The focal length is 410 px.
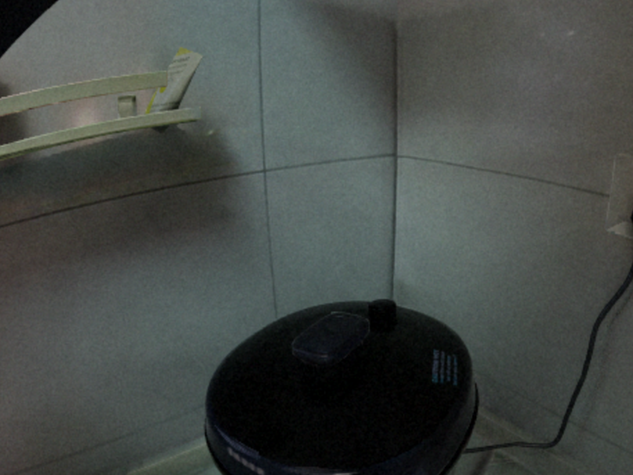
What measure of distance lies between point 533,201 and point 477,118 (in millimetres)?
131

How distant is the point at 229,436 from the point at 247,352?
11.6 cm

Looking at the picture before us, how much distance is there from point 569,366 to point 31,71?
697 mm

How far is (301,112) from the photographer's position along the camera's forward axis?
20.27 inches

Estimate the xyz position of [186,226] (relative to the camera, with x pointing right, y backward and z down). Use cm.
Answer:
(-15.2, -46.6, -1.4)

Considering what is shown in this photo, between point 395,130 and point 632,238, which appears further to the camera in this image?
point 395,130

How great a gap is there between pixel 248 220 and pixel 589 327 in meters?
0.438

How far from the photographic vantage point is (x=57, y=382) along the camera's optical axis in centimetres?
40.6

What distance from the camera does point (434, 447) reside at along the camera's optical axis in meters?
0.291

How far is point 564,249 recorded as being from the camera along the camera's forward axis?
1.378 feet

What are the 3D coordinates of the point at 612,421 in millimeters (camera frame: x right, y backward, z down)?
(366, -380, 225)

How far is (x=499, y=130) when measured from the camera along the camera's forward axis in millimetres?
466

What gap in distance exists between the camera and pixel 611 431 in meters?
0.381

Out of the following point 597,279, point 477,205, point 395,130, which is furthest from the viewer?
point 395,130

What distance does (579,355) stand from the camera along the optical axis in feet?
1.369

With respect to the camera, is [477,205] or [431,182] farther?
[431,182]

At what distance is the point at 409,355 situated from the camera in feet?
1.275
